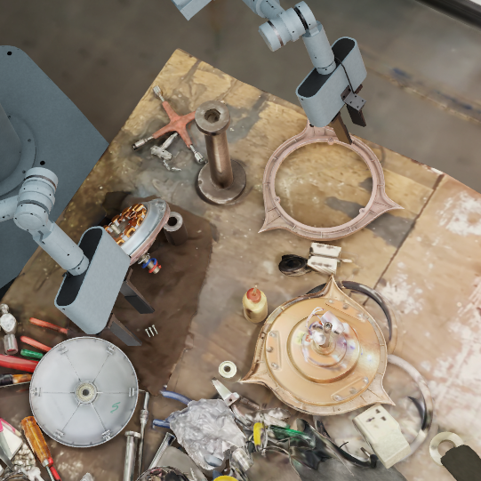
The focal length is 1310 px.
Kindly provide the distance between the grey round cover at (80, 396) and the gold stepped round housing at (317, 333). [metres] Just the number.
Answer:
0.46
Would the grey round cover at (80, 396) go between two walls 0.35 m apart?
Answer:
Yep.
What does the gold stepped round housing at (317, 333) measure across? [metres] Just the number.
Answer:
0.24
